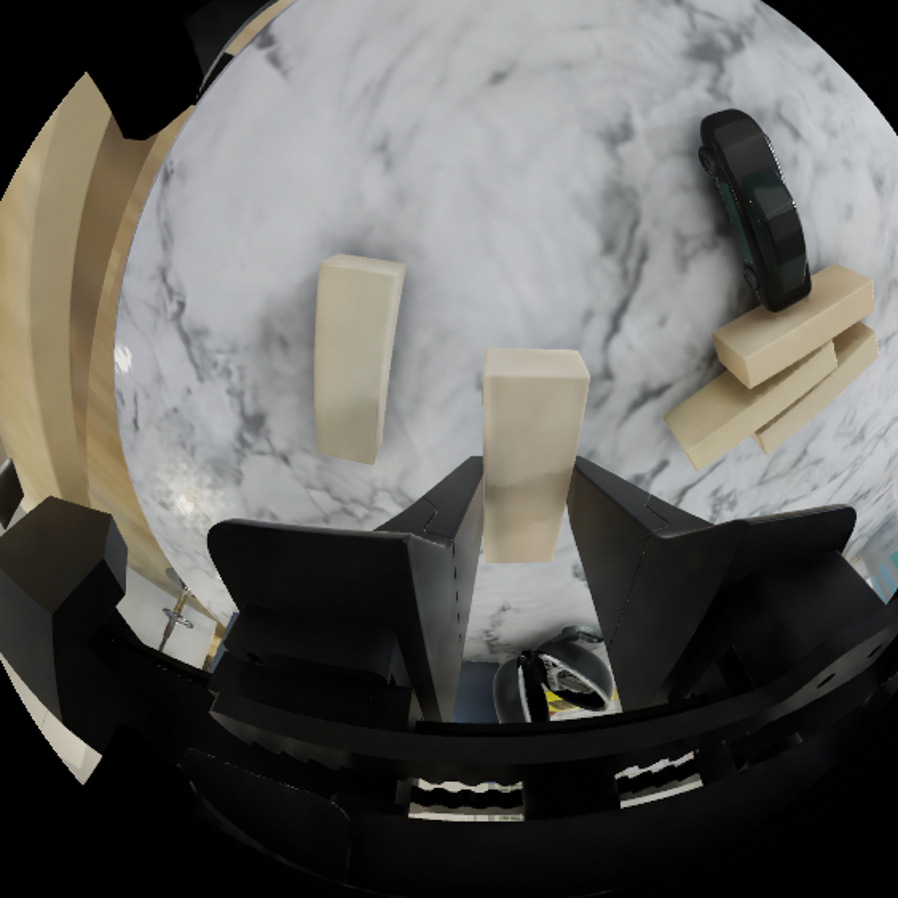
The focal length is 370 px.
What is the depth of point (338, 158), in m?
0.088
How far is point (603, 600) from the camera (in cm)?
7.8
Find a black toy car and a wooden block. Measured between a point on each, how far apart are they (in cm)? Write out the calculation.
Black toy car: pixel (768, 267), depth ≈ 9.1 cm
Wooden block: pixel (530, 500), depth ≈ 10.7 cm
Offset across the image ≈ 10.9 cm
Depth offset = 10.7 − 9.1 = 1.6 cm
Total distance = √(offset across the image² + depth offset²) = √(10.9² + 1.6²) = 11.0 cm
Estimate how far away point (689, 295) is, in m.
0.113
